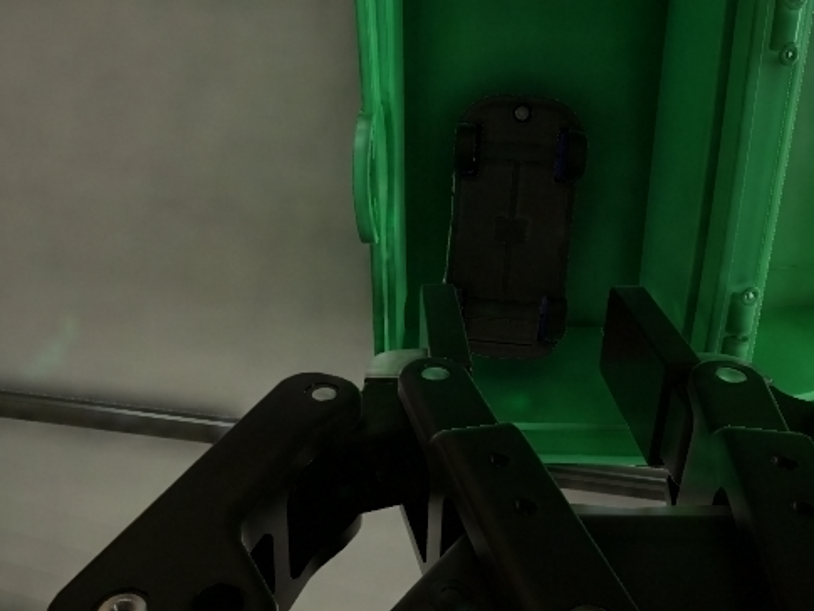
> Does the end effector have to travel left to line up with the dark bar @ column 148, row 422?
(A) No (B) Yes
(B)
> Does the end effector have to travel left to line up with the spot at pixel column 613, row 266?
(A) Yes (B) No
(B)
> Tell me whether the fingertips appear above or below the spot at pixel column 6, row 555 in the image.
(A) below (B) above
(B)
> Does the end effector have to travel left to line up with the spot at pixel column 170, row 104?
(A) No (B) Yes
(B)
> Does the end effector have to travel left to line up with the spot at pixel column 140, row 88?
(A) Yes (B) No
(A)
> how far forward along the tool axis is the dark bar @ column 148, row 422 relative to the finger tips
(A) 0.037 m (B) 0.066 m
(B)
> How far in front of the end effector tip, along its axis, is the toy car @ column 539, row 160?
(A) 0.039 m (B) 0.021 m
(A)
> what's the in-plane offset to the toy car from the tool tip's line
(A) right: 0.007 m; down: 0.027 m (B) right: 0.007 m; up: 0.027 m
(B)
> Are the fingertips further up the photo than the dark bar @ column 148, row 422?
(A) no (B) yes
(B)
